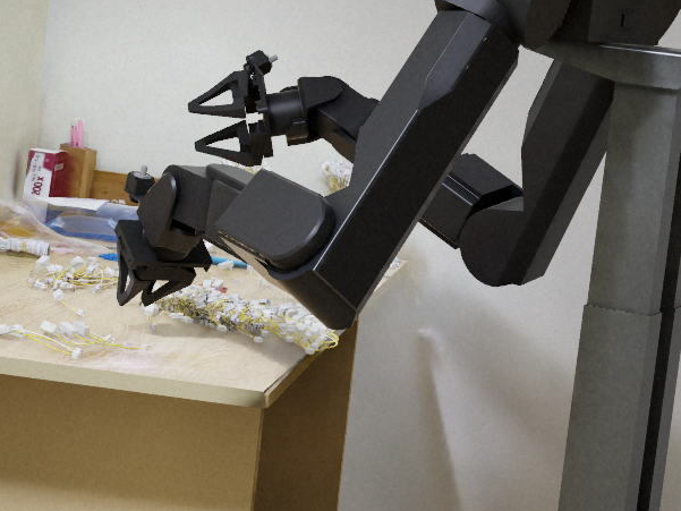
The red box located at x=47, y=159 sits 3.5 metres from the camera.
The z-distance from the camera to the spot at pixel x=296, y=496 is 3.3 metres.
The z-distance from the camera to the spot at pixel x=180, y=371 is 2.4 metres.
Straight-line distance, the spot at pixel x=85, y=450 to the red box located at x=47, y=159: 1.1 metres.
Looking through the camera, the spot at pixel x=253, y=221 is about 2.2 metres away.
